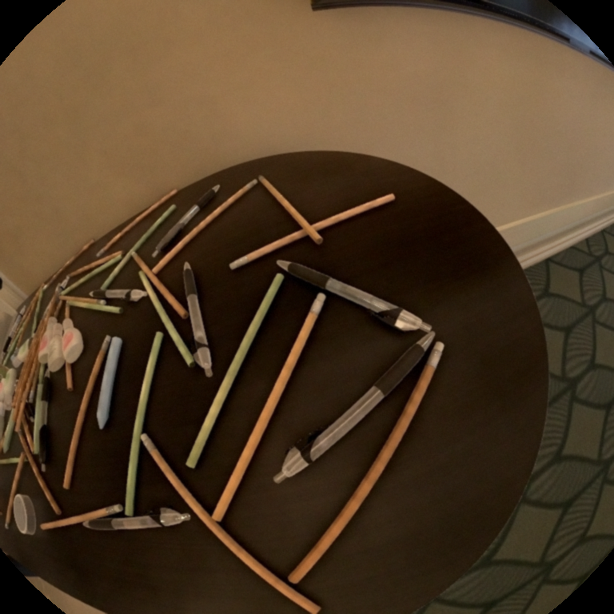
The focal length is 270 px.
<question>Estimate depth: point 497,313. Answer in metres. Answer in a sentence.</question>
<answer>From the lens, point 497,313 is about 0.173 m away.</answer>
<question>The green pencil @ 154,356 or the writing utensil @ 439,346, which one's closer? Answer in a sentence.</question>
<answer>Checking the writing utensil @ 439,346 against the green pencil @ 154,356, the one with less depth is the writing utensil.</answer>
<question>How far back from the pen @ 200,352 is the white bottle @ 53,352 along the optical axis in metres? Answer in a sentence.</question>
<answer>The extra depth of the white bottle @ 53,352 over the pen @ 200,352 is 0.041 m.</answer>
